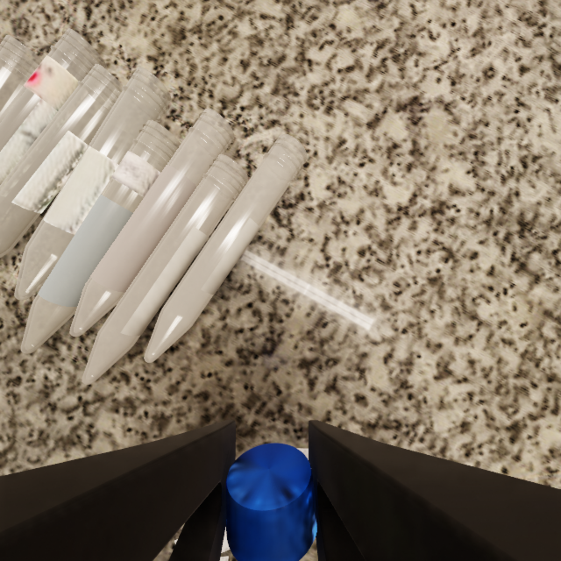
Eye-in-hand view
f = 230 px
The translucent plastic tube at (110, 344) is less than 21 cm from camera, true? yes
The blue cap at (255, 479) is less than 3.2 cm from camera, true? no
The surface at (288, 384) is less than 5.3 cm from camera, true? no
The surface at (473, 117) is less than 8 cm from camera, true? no
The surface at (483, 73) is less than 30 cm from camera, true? yes
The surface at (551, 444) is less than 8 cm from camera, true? no
